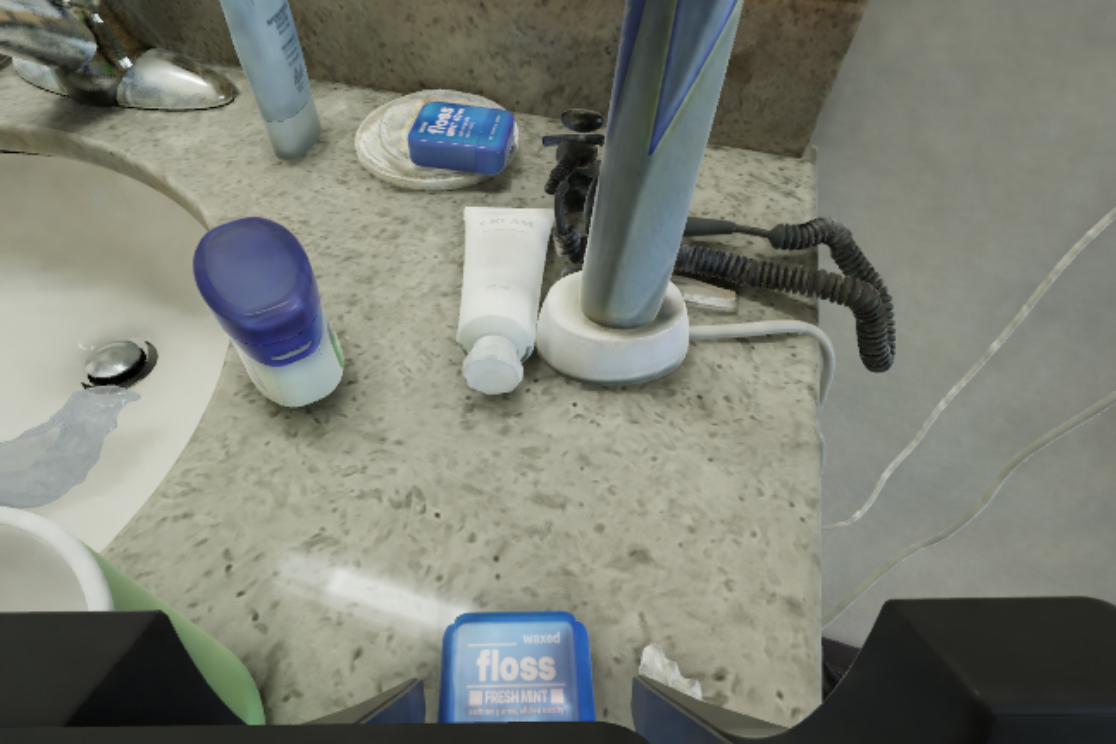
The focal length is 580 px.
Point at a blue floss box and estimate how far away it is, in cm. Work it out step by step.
Pixel: (491, 142)
Edge pixels: (409, 131), (512, 144)
Size in the image = √((512 − 409)² + (144 − 131)²) = 104 px
Actual size ≈ 5.4 cm
Depth = focal length × actual size ÷ size in the image = 580 × 5.4 ÷ 104 = 30.1 cm
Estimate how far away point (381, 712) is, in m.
0.108
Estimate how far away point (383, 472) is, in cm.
20.7
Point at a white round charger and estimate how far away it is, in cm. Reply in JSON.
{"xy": [591, 357], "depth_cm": 21.8}
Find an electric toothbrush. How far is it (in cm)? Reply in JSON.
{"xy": [686, 62], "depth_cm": 14.2}
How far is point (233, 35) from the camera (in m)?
0.274
